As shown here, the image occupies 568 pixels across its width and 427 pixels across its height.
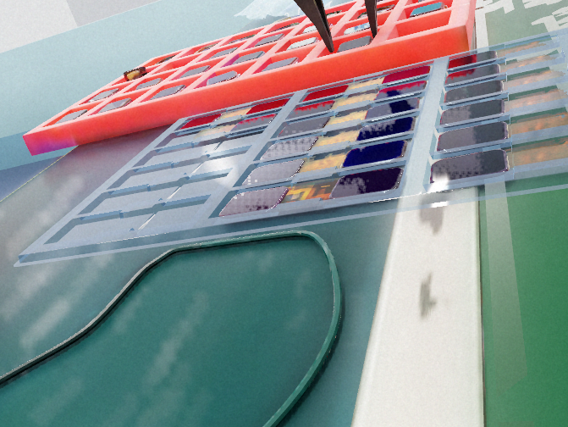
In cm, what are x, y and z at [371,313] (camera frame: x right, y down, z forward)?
(3.6, 4.1, 25.6)

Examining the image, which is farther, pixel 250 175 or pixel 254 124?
pixel 254 124

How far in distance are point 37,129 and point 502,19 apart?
0.535m

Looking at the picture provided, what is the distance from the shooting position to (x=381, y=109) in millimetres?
473

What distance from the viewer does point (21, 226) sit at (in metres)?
0.510

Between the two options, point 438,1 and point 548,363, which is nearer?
point 548,363

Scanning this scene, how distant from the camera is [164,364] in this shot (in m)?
0.268

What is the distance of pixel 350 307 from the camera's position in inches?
10.38

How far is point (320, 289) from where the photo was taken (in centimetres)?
28.4

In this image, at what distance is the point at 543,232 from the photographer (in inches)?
10.81

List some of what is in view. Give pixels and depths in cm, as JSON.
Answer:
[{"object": "plastic screen tray", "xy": [146, 192], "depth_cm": 47.9}]

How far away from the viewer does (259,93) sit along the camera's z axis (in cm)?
62.5

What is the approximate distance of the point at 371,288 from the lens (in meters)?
0.272

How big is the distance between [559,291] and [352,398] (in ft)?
0.294

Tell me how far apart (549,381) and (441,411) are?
36 mm

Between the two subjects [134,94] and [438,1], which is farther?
[134,94]

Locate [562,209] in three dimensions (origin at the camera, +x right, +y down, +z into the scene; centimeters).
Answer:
(12.6, -0.2, 28.6)
